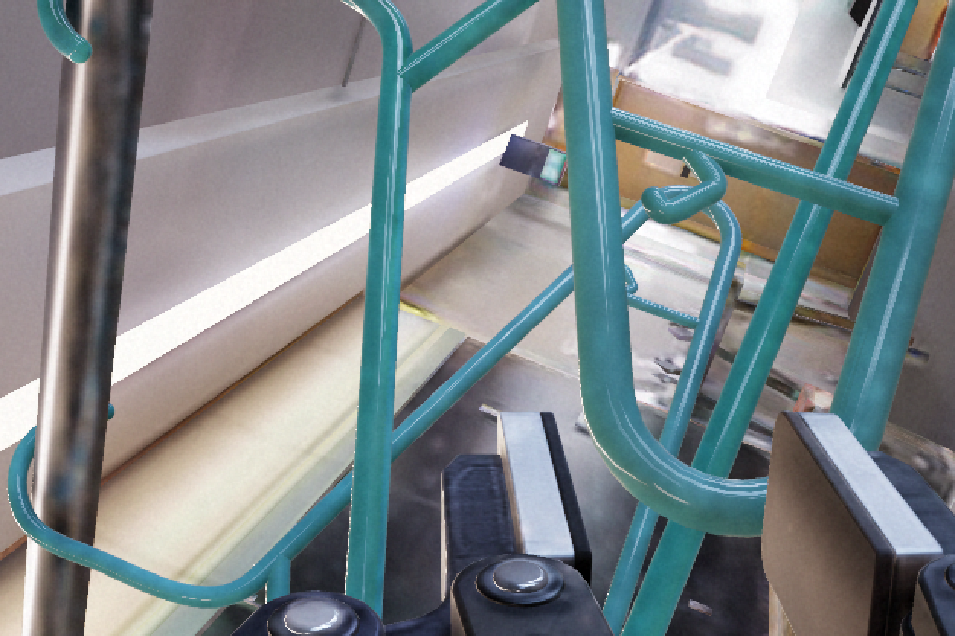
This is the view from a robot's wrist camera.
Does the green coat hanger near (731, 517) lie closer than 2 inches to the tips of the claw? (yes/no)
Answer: yes
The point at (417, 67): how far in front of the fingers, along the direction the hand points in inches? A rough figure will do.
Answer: 9 inches
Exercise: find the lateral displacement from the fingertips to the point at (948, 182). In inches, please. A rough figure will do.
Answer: 2 inches right
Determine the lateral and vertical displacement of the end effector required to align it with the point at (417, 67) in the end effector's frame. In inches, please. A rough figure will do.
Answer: 1 inch left / 0 inches up
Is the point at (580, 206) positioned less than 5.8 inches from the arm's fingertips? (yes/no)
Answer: yes
